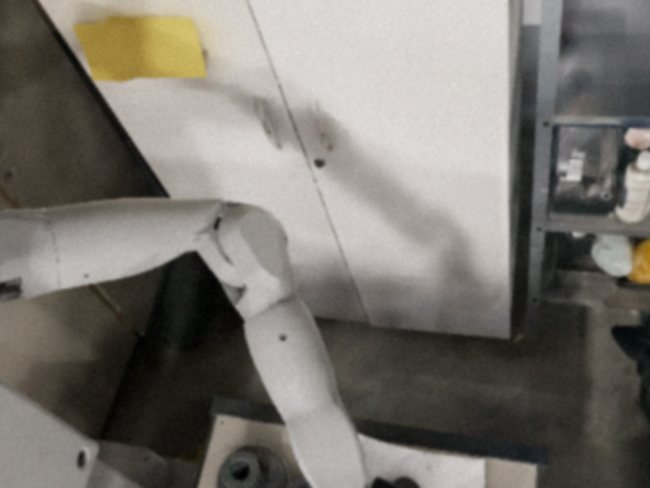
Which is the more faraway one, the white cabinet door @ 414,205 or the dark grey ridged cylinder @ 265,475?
white cabinet door
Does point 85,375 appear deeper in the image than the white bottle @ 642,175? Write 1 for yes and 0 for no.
1
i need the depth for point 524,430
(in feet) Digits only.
6.5
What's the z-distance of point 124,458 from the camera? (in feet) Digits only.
5.7
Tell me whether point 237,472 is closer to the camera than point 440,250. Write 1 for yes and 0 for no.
1
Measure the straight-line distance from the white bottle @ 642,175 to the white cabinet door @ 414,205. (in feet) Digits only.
1.5
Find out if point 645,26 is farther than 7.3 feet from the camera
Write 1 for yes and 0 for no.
0
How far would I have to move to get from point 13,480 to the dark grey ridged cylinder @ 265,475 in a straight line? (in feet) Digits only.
1.5
